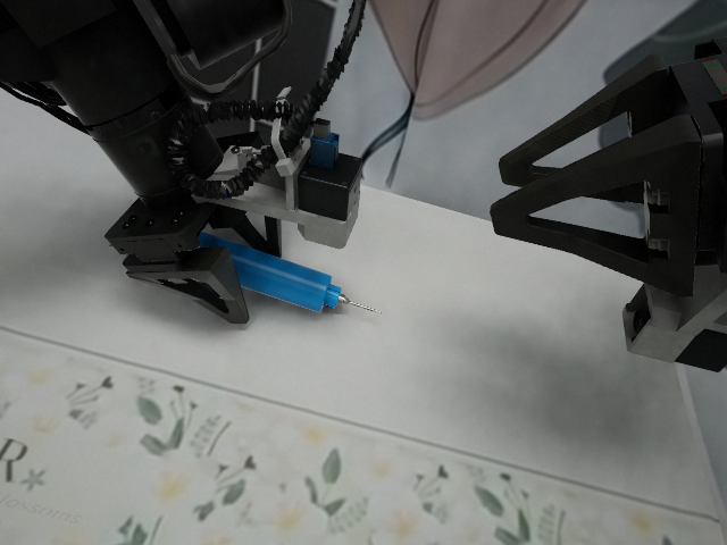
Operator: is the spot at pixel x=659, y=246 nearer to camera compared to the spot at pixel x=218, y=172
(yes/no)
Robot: Yes
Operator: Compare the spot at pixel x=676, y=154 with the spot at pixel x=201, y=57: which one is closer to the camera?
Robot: spot at pixel x=676, y=154
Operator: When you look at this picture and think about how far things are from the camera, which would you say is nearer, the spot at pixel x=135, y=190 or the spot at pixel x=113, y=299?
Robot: spot at pixel x=135, y=190
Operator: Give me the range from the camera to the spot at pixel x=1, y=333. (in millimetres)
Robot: 311
